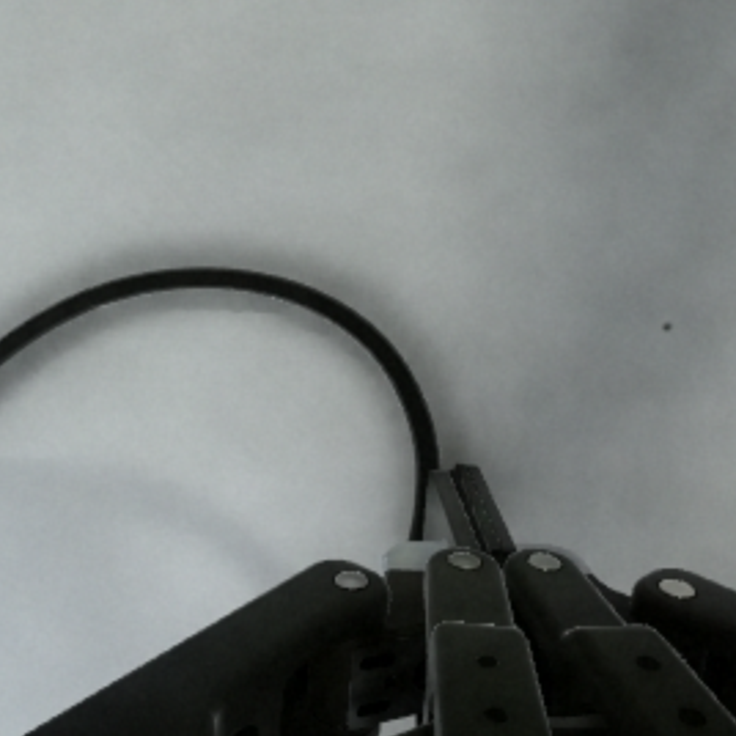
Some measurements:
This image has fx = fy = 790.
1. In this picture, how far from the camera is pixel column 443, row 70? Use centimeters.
15.1 cm
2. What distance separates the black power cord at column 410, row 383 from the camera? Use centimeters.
16.2 cm
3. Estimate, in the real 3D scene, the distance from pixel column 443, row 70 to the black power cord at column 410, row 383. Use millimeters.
61 mm
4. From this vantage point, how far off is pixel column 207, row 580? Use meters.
0.179 m
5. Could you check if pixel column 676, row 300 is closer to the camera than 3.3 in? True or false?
false
